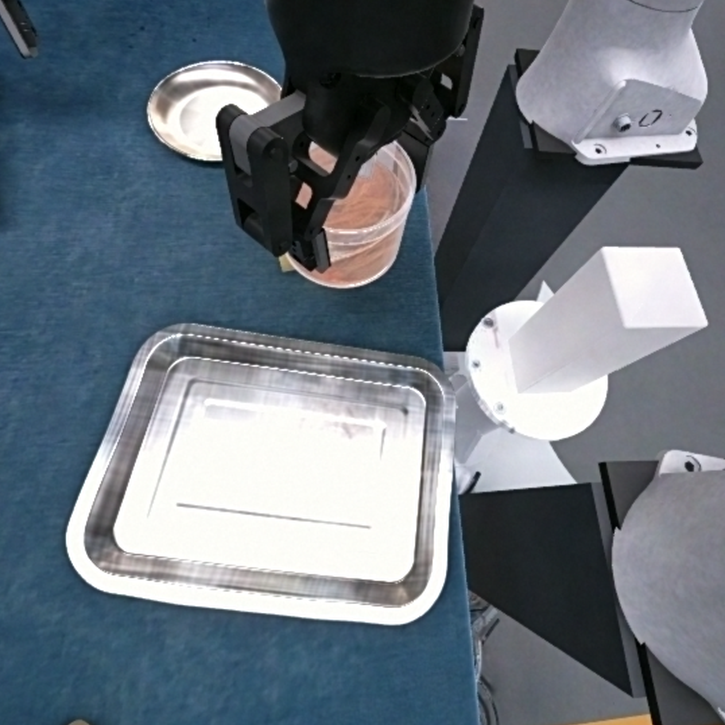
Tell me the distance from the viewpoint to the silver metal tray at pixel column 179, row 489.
32.9 centimeters
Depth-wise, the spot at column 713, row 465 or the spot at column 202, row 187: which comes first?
The spot at column 713, row 465
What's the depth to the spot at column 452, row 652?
30.7 centimeters
